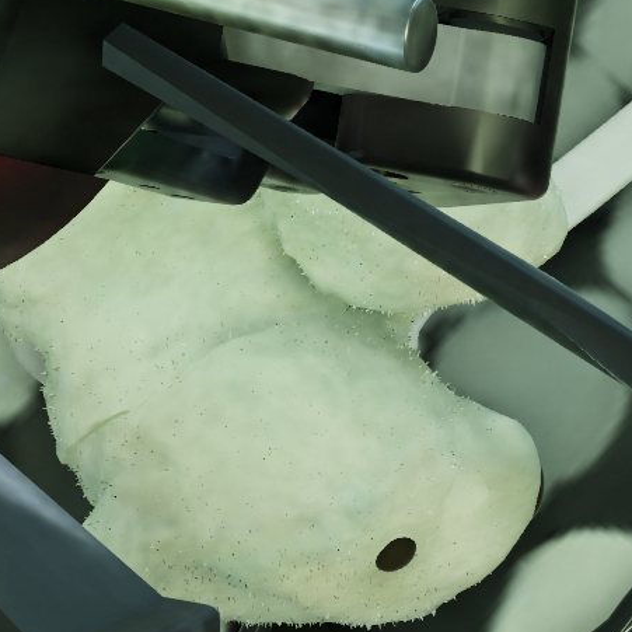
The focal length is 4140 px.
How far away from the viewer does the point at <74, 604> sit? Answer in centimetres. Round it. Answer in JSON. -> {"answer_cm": 39}
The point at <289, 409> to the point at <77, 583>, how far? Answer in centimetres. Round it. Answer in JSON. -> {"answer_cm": 30}
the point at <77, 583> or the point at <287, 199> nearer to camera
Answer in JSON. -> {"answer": "point at <77, 583>"}
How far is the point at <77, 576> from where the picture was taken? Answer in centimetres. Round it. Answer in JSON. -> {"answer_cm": 39}
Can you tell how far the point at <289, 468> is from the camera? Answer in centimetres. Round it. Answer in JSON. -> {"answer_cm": 69}
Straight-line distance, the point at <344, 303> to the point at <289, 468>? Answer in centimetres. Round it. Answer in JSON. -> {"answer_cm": 3}
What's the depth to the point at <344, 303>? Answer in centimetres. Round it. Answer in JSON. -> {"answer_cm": 70}
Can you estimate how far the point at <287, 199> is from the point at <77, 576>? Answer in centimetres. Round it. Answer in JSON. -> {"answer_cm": 30}
